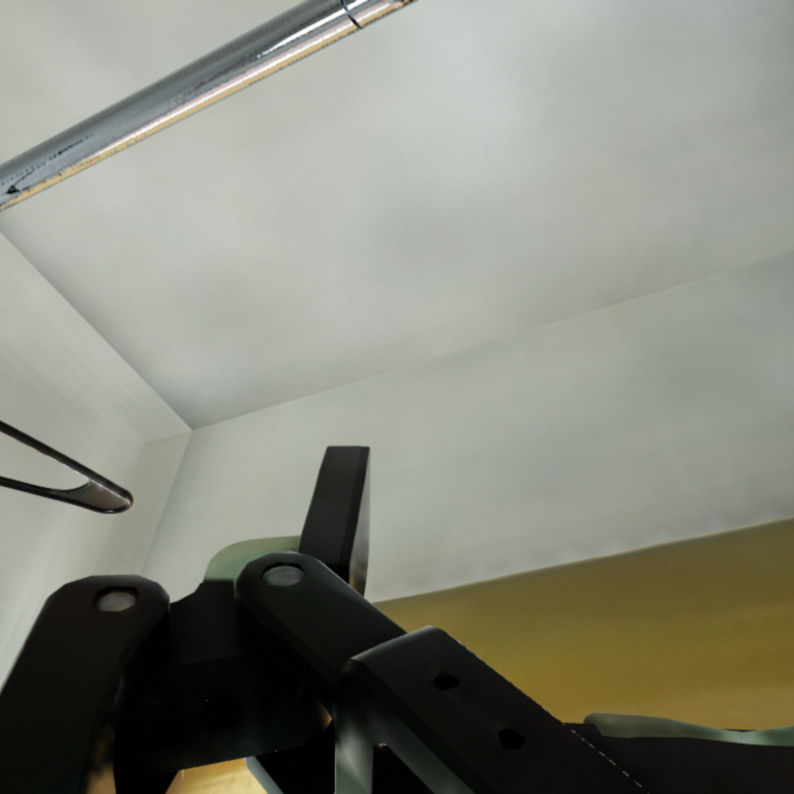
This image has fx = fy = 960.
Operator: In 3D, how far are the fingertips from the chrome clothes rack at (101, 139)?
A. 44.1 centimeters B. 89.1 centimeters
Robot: A
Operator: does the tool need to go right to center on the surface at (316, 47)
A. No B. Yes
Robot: A
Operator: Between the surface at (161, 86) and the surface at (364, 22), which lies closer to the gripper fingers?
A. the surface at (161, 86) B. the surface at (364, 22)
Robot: B
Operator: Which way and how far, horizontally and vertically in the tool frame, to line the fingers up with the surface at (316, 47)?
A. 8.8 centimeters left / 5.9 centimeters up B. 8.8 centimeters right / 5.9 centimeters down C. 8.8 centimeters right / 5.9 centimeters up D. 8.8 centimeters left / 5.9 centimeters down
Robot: A
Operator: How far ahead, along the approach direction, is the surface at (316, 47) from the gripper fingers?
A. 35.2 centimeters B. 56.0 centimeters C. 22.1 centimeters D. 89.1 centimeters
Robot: A
